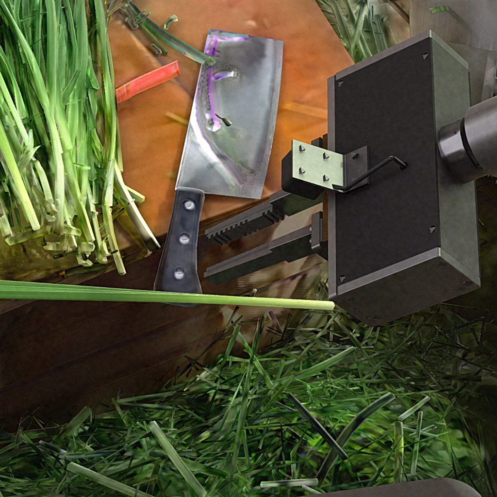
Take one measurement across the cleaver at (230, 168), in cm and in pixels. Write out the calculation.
True size ≈ 6.7 cm
Edges: (181, 158), (265, 176)
Size in pixels = √((265 - 181)² + (176 - 158)²) = 86 px
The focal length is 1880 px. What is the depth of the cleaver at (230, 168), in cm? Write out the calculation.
Depth = focal length · true size / size in pixels = 1880 · 6.7 / 86 = 146.5 cm
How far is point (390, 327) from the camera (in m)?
1.695
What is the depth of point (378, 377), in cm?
161.9
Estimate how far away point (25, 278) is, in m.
1.405
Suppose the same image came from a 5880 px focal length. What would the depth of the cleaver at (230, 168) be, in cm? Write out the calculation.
Depth = focal length · true size / size in pixels = 5880 · 6.7 / 86 = 458.1 cm
